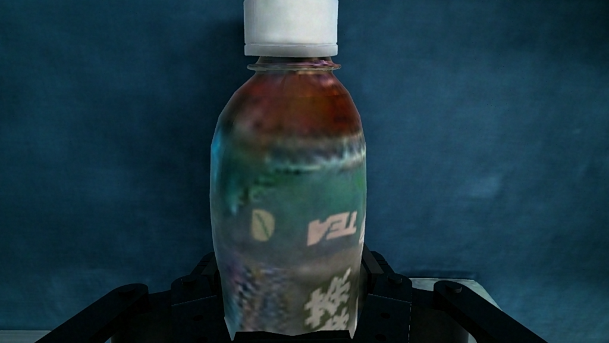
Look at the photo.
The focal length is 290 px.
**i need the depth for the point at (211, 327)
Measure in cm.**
~7.1 centimeters

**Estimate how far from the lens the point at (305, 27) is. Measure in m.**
~0.084 meters

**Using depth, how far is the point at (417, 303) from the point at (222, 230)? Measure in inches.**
~2.8 inches

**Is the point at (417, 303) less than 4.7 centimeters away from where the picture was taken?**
no

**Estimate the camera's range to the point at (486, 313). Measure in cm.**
~8.6 centimeters

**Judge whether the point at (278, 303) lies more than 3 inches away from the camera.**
yes

